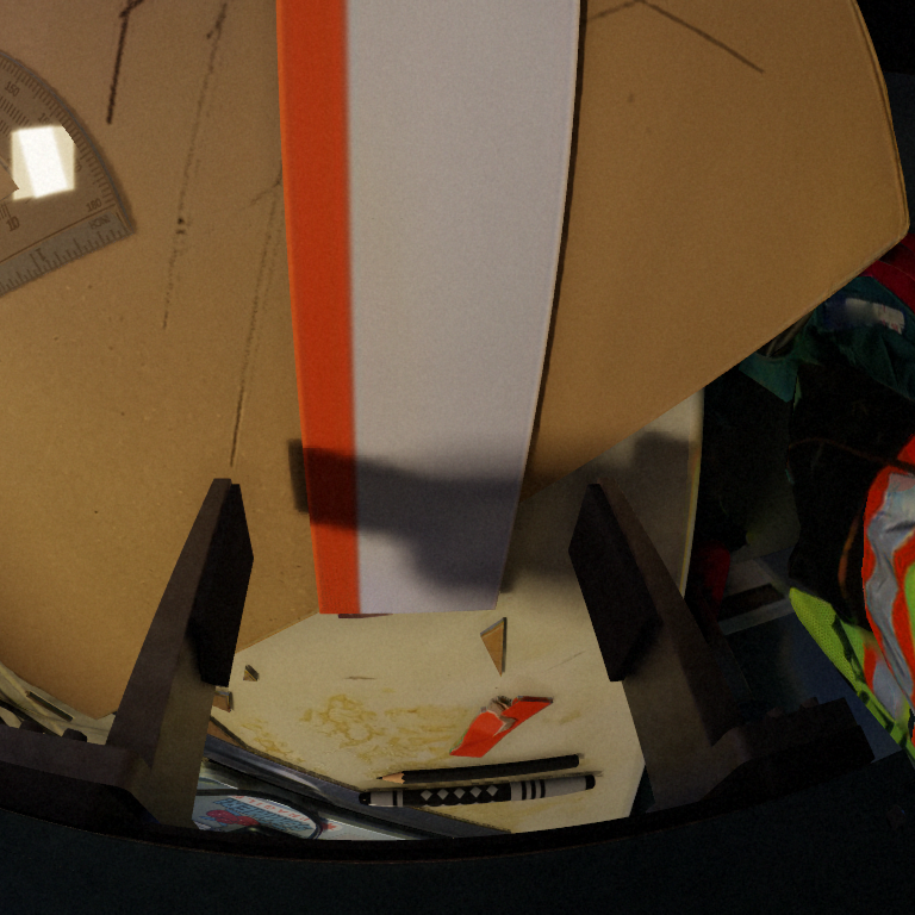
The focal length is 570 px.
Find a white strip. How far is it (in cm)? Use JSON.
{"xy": [425, 135], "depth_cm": 9.9}
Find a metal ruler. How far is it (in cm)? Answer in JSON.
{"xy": [341, 797], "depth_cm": 29.8}
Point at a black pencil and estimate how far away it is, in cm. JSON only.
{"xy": [573, 763], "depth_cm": 26.4}
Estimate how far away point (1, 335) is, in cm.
12.6
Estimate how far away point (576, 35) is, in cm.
8.5
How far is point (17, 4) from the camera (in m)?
0.078
